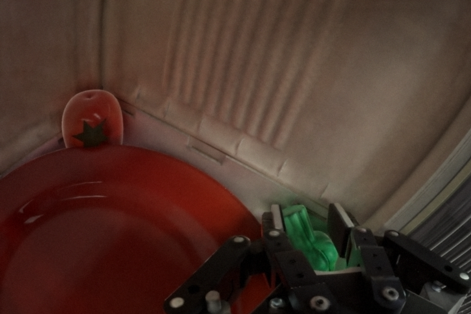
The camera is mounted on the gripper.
Measured left/right from the fingertips, the toy tomato at <92, 113> sits seven inches to the left.
Measured left/right from the fingertips, point <79, 130> sits seven inches to the left.
Measured left/right from the fingertips, point <179, 67> sits four inches to the left.
